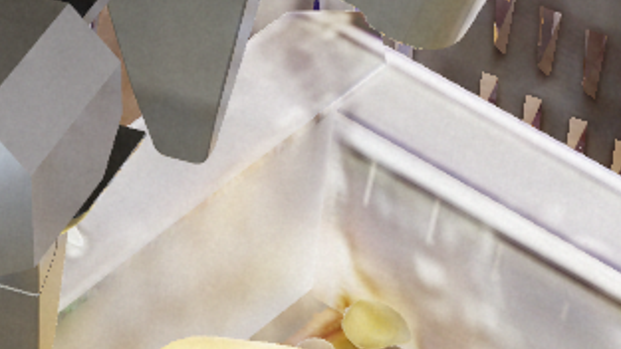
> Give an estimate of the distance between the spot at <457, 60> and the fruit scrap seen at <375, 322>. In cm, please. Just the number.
47
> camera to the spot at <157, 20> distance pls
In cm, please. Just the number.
75
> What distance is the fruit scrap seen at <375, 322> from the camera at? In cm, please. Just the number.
84
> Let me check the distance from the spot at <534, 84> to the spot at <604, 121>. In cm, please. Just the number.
3
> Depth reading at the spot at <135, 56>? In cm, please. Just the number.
76
